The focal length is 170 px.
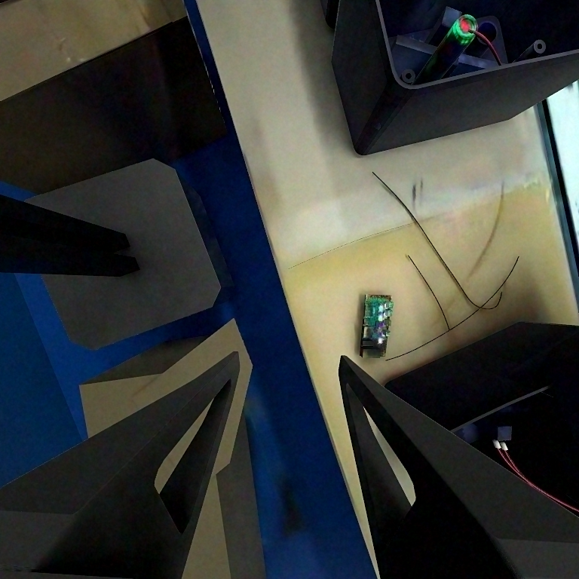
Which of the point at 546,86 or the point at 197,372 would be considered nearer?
the point at 546,86

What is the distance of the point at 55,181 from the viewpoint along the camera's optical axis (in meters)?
0.714

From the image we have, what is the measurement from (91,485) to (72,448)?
0.047 ft

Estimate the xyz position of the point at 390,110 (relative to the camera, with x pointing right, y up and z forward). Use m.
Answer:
(0.085, 0.150, 0.144)

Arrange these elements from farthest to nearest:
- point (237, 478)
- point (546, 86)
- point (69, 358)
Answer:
point (69, 358)
point (237, 478)
point (546, 86)

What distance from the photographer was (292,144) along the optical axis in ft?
0.675

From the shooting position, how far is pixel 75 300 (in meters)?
0.656

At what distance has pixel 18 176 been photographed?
0.641 metres

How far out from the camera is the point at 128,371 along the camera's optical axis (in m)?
0.583

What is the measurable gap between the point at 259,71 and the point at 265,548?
6.335 feet

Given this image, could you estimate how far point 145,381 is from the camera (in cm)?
53.4

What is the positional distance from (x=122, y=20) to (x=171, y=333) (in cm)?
109.2

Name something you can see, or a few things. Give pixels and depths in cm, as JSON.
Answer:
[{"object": "circuit board", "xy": [373, 311], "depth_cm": 20.8}]

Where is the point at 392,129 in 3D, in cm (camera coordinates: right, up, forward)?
(10.0, 15.6, 16.8)

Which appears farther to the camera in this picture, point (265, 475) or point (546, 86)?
point (265, 475)

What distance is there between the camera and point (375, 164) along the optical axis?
0.213 m

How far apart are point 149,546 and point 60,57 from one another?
1023 mm

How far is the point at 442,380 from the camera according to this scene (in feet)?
0.616
